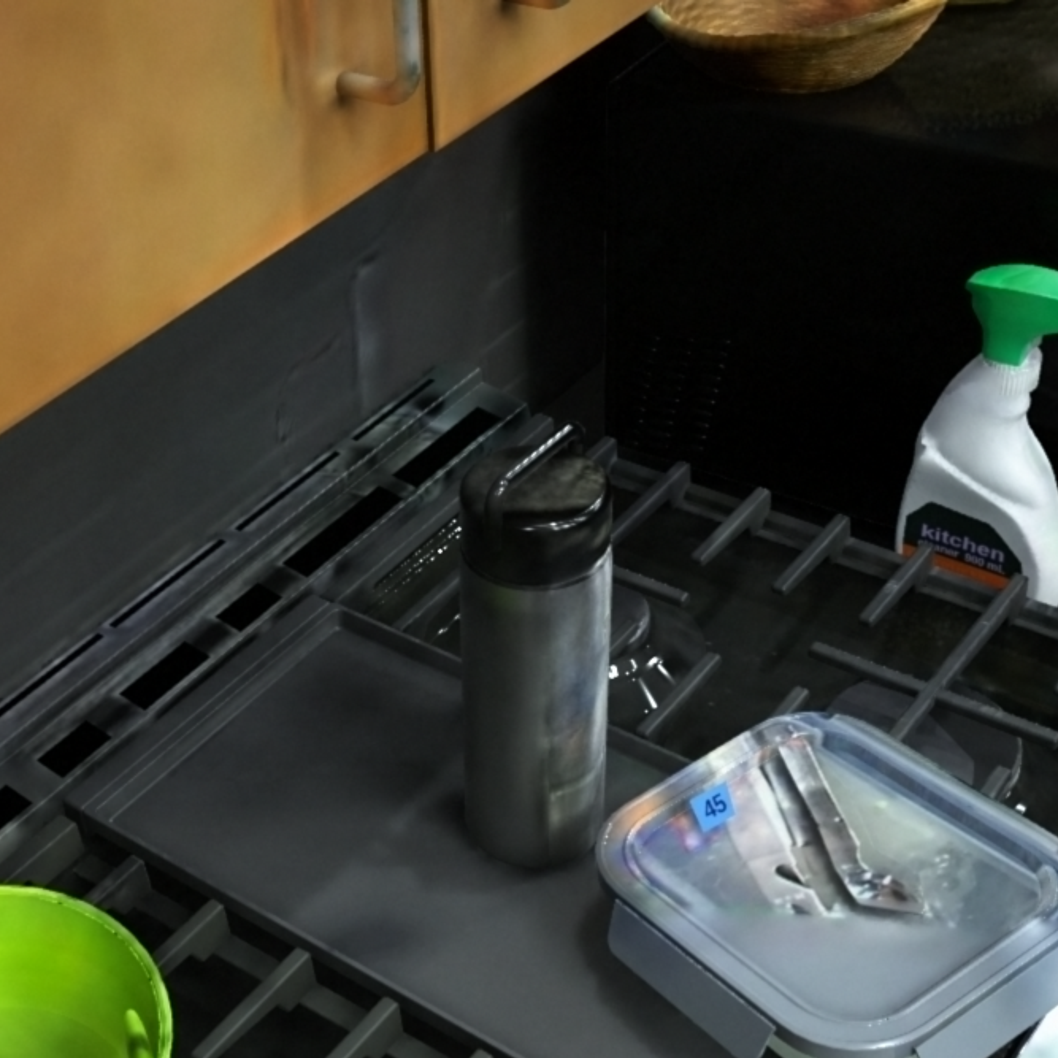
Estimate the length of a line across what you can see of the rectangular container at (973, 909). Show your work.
Actual size ≈ 21.5 cm
Edge pixels: (642, 793), (1027, 1027)
Size in pixels = √((1027 − 642)² + (1027 − 793)²) = 451 px
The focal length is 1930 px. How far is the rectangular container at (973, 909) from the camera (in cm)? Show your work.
Depth = focal length × actual size / size in pixels = 1930 × 21.5 / 451 = 92.0 cm
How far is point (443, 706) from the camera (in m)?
1.143
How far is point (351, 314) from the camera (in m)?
1.302
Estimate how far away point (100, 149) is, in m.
0.642
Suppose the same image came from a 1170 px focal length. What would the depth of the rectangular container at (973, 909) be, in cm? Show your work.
Depth = focal length × actual size / size in pixels = 1170 × 21.5 / 451 = 55.8 cm
